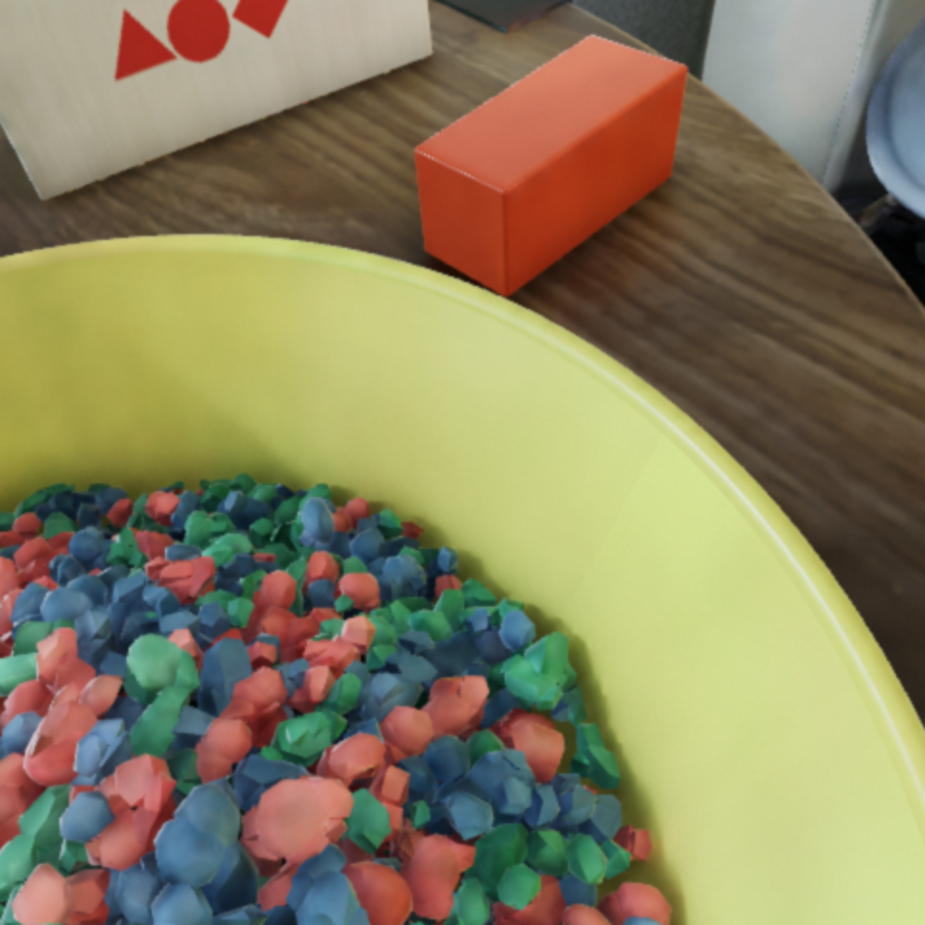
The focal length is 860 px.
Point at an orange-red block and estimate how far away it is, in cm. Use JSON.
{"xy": [576, 108], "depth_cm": 19.4}
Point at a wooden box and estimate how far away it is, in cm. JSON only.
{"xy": [167, 14], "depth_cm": 23.8}
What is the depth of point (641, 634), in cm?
9.8
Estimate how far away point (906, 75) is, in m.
1.40
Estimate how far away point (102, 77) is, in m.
0.24
